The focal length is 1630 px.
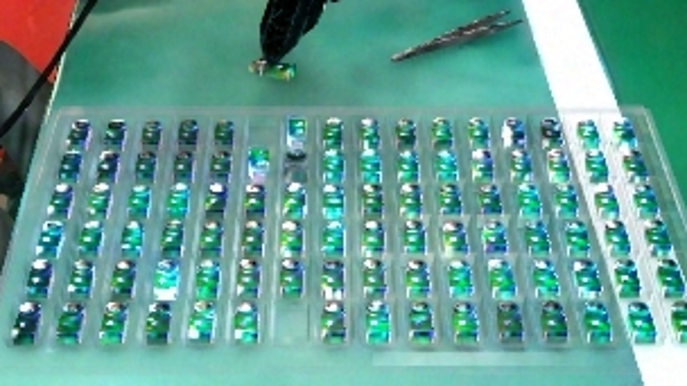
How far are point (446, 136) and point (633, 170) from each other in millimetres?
124

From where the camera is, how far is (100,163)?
1038 mm

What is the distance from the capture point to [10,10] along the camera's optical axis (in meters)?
2.47

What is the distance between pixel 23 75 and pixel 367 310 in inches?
24.60

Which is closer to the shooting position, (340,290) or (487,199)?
(340,290)

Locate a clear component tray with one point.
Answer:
[168,292]

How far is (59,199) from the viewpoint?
1.00 meters

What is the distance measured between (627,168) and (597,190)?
0.128 ft

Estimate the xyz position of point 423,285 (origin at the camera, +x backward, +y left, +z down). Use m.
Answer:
(-0.918, -0.045, 0.052)

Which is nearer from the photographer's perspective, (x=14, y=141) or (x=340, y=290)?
(x=340, y=290)

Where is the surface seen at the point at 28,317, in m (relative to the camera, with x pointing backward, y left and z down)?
(-0.890, 0.172, 0.068)

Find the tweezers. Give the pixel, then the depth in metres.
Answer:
[459,32], 1.213 metres

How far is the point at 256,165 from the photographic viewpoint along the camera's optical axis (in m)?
1.03

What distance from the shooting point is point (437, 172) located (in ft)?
3.38

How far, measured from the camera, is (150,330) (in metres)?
0.88

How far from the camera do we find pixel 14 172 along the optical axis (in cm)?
143.5

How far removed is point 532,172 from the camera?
3.378ft

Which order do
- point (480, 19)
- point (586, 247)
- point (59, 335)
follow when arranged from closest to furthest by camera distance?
point (59, 335) < point (586, 247) < point (480, 19)

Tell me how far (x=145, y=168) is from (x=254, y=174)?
0.07m
